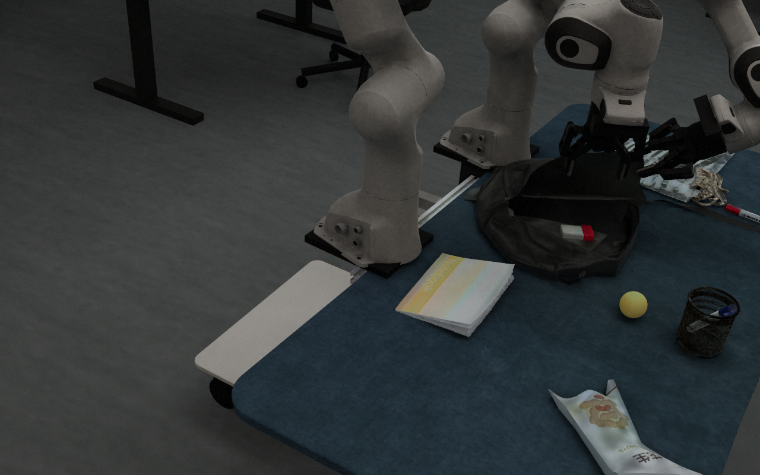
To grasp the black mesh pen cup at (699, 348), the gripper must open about 0.08m.
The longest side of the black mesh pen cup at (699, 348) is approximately 0.13m.
